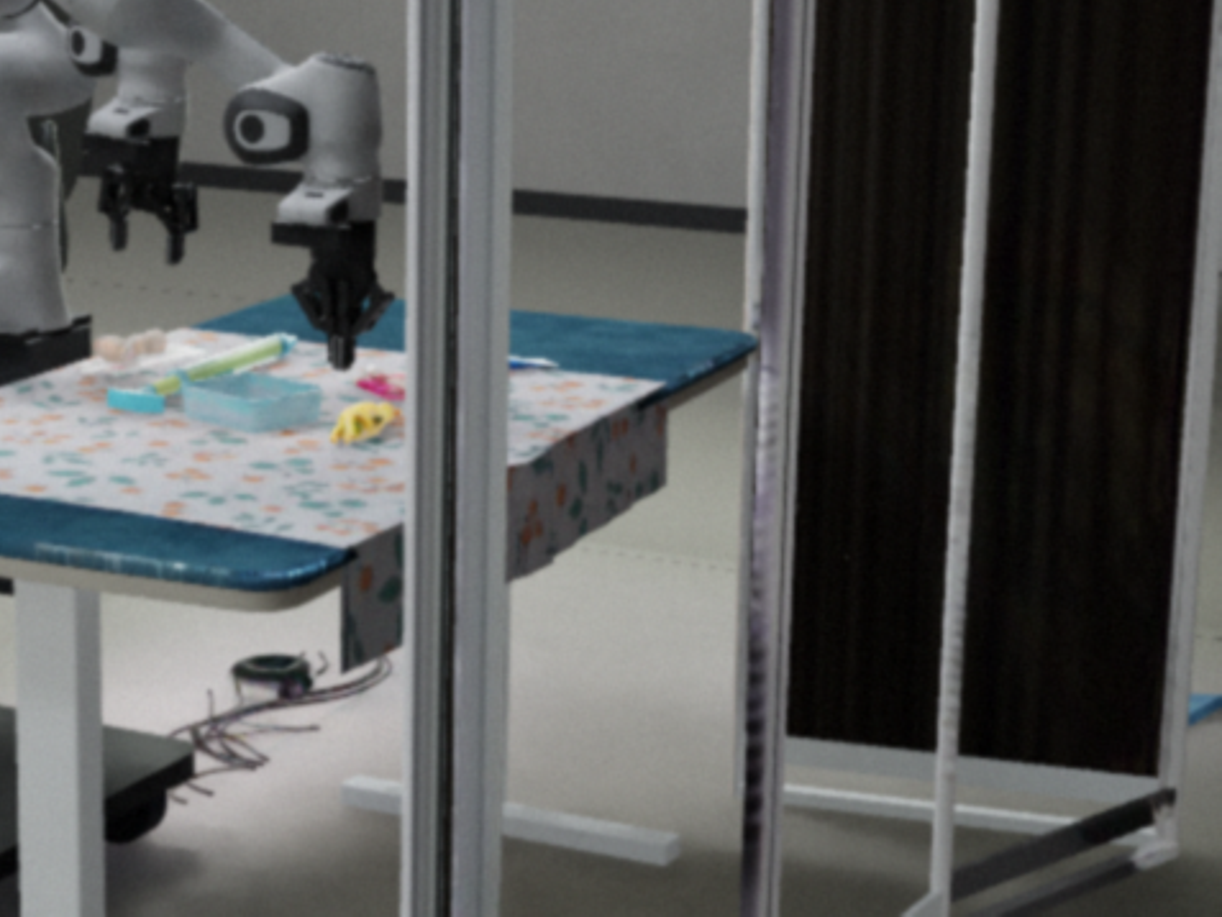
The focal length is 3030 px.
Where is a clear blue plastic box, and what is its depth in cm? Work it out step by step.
Position in the image: (244, 408)
Opposite edges: (185, 402), (319, 402)
Size in the image = 319 − 185 = 134 px
Physical size ≈ 15.7 cm
Depth = focal length × physical size ÷ size in the image = 3030 × 15.7 ÷ 134 = 355.0 cm
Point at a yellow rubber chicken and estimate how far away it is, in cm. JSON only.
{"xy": [359, 423], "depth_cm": 341.2}
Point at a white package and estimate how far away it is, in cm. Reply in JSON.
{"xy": [178, 354], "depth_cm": 386.6}
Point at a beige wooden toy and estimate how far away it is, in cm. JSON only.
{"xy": [129, 349], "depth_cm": 379.3}
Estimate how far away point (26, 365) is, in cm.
399.2
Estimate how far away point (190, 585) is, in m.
2.91
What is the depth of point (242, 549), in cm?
295.8
